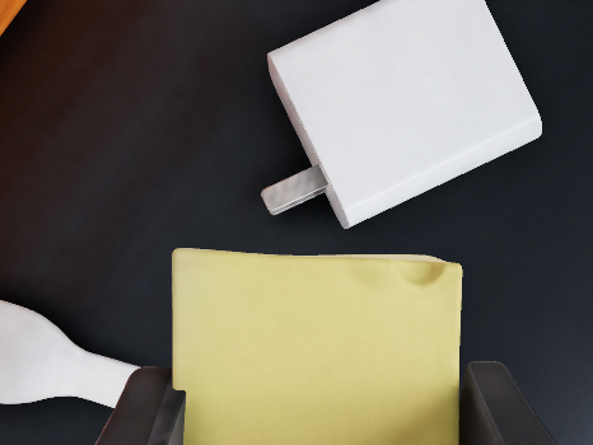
1. aligned with the white charger plug within 0.035 m?
yep
2. aligned with the white fork within 0.039 m?
nope
3. How far forward, along the gripper's axis, is the white charger plug from the tips of the jaws?
0.087 m
4. What's the distance to the white fork from the camera position?
0.182 m
